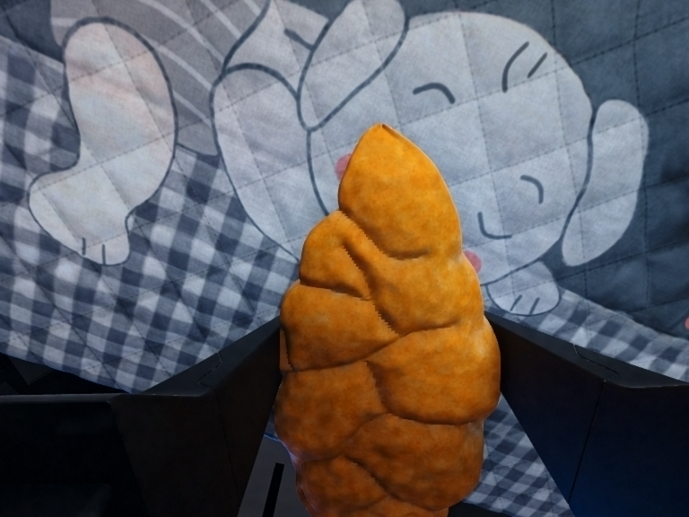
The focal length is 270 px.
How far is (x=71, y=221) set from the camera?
13.8 cm

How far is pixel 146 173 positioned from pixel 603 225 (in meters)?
0.225

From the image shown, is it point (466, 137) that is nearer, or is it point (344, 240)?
point (344, 240)

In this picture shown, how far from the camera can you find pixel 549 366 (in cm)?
7.1

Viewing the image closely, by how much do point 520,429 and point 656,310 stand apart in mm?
104

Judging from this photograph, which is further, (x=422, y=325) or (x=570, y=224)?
(x=570, y=224)

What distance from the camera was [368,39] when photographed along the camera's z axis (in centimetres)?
11.4

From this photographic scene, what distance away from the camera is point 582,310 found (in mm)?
150

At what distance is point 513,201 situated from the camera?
13.2 centimetres

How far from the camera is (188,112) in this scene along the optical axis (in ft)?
0.403

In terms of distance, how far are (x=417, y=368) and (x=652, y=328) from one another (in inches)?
6.47

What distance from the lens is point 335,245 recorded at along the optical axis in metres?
0.080

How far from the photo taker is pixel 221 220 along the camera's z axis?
0.137m

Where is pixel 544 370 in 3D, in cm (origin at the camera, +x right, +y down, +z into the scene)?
(5.3, 3.0, 7.3)

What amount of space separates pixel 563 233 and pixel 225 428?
16.4 cm

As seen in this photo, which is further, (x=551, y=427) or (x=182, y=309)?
(x=182, y=309)

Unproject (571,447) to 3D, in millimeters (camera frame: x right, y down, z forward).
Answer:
(55, 46, 66)

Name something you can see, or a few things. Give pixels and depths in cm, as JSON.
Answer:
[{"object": "orange braided bread", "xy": [362, 345], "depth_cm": 8.3}]
